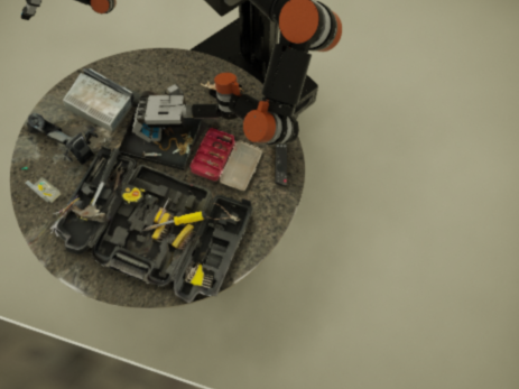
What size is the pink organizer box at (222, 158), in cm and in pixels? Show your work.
Actual size ~ 20.4 cm
Edge pixels: (198, 148), (254, 172)
Size in the image = sqrt((254 - 198)**2 + (172 - 148)**2) = 61 px
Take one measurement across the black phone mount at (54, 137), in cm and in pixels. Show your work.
Actual size ~ 22.3 cm
Edge pixels: (28, 129), (91, 150)
Size in the image = sqrt((91 - 28)**2 + (150 - 129)**2) = 66 px
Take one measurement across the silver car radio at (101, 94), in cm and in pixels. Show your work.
Actual size ~ 15.6 cm
Edge pixels: (88, 119), (110, 79)
Size in the image = sqrt((110 - 88)**2 + (119 - 79)**2) = 46 px
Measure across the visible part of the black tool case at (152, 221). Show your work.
Actual size ~ 35.9 cm
Edge pixels: (129, 276), (172, 176)
Size in the image = sqrt((172 - 129)**2 + (276 - 176)**2) = 109 px
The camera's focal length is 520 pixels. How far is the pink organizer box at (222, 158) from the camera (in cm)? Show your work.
Depth = focal length * actual size / size in the image = 520 * 20.4 / 61 = 173.9 cm
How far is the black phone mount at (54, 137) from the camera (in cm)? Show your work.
Depth = focal length * actual size / size in the image = 520 * 22.3 / 66 = 175.7 cm
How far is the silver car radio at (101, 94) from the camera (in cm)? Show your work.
Depth = focal length * actual size / size in the image = 520 * 15.6 / 46 = 176.3 cm
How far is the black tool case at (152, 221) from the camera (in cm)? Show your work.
Depth = focal length * actual size / size in the image = 520 * 35.9 / 109 = 171.3 cm
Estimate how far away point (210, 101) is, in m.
1.87
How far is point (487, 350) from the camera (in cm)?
244.0
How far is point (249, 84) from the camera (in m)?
1.92
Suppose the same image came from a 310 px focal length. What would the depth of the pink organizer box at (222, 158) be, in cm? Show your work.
Depth = focal length * actual size / size in the image = 310 * 20.4 / 61 = 103.7 cm
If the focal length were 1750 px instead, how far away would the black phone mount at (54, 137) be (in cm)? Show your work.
Depth = focal length * actual size / size in the image = 1750 * 22.3 / 66 = 591.3 cm
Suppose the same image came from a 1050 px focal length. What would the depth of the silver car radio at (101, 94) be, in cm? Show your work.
Depth = focal length * actual size / size in the image = 1050 * 15.6 / 46 = 356.1 cm
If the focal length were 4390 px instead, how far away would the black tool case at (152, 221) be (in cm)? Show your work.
Depth = focal length * actual size / size in the image = 4390 * 35.9 / 109 = 1445.9 cm
